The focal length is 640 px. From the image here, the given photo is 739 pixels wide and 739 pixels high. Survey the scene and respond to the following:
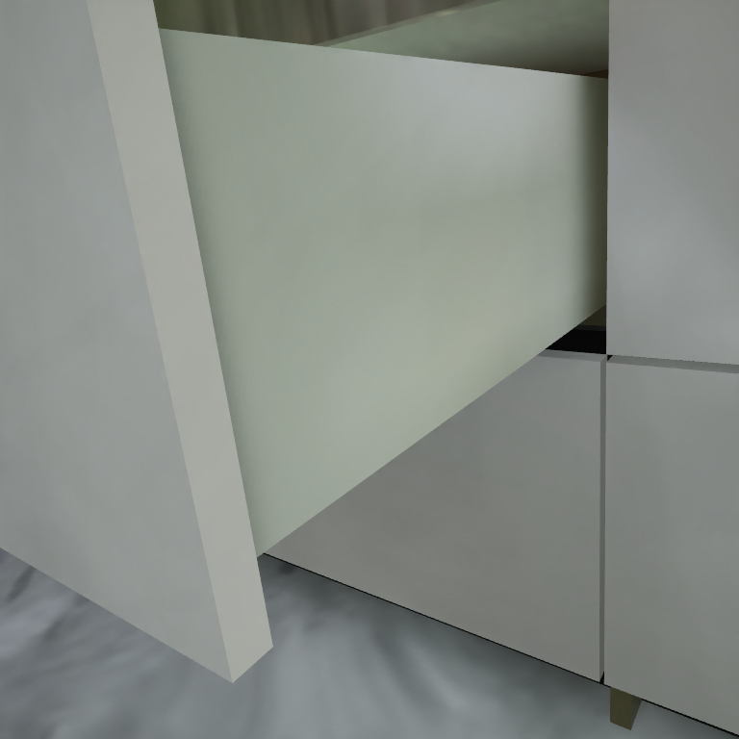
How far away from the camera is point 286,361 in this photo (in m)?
0.22

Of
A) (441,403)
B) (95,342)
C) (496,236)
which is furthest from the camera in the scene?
(496,236)

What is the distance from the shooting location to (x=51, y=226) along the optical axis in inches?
6.65

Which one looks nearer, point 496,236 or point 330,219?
point 330,219

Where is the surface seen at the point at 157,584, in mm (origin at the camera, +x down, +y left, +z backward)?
(67, 66, -197)

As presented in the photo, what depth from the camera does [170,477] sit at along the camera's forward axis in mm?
172

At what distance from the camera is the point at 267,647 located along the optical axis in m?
0.20

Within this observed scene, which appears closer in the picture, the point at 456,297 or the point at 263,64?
the point at 263,64

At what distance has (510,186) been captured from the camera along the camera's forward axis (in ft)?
1.14

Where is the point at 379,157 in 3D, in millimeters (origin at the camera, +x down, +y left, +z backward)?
(-85, -4, -254)

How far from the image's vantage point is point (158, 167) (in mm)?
150

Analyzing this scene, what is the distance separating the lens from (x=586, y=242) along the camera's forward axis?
0.46 metres

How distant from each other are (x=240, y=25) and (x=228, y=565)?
1.683 ft

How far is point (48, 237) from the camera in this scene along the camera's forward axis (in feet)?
0.56

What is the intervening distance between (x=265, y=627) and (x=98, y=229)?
0.13 meters

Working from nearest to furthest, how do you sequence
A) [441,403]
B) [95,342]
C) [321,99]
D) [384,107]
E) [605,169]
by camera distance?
[95,342], [321,99], [384,107], [441,403], [605,169]

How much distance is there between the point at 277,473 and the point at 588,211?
0.33m

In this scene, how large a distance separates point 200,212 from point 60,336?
0.179 feet

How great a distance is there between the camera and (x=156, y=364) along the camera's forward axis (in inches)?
6.27

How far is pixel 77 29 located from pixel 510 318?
27.4 centimetres

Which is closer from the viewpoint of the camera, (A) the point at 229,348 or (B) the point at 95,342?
(B) the point at 95,342

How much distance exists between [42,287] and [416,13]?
1.231 feet

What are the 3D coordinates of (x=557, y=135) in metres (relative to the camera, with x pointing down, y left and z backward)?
(-0.145, -0.117, -0.394)
